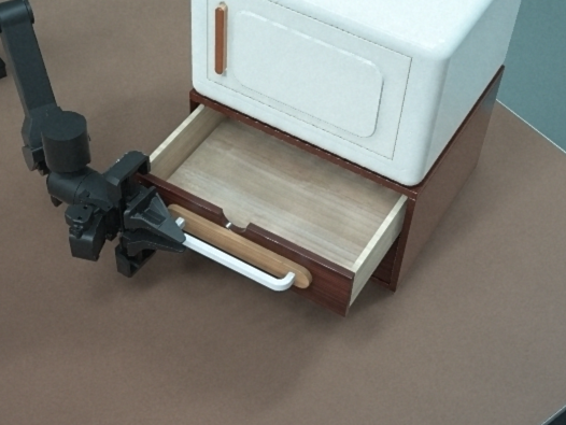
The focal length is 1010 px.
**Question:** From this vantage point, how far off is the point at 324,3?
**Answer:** approximately 1.14 meters

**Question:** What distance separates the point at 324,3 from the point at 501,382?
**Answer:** approximately 0.56 meters

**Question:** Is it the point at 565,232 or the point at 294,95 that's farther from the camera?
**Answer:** the point at 565,232

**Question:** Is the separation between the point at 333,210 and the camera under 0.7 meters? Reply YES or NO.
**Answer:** NO

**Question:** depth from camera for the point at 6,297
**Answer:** approximately 1.38 meters

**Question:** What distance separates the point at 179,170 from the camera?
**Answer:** approximately 1.39 meters

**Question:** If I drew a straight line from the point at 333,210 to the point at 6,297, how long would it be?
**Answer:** approximately 0.46 meters

